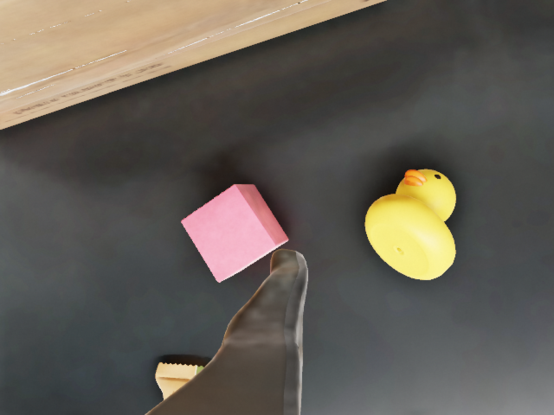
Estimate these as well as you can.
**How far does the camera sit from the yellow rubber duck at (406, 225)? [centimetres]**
27

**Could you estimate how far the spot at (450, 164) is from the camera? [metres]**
0.30

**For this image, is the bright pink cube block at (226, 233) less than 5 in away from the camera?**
nope

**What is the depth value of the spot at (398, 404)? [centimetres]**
31

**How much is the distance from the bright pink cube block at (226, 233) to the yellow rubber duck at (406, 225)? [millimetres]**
87

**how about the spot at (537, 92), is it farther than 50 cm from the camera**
nope

